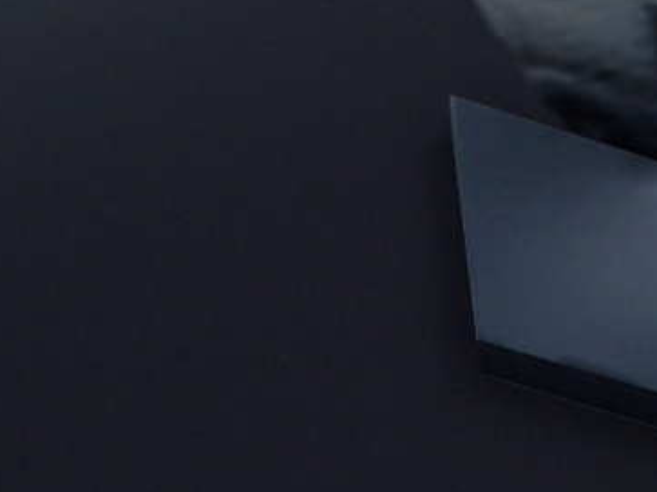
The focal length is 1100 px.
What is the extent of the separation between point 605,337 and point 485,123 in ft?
0.14

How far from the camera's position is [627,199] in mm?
136

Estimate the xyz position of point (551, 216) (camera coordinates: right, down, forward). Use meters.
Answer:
(0.028, -0.004, 0.136)

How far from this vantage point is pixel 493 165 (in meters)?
0.14

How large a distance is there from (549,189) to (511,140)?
1.1cm

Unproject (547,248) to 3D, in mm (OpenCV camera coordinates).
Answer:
(27, 0, 133)

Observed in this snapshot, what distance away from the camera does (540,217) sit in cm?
13.7

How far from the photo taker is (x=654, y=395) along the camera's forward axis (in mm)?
117

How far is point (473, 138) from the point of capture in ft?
0.49

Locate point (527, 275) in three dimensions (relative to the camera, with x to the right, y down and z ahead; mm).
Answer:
(24, 4, 130)

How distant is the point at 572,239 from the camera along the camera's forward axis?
0.13 m

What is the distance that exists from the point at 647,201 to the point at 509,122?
2.5cm

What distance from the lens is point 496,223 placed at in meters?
0.14

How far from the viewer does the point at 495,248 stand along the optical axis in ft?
0.44

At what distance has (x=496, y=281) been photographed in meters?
0.13

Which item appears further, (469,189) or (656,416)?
(469,189)

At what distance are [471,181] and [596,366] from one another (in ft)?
0.11
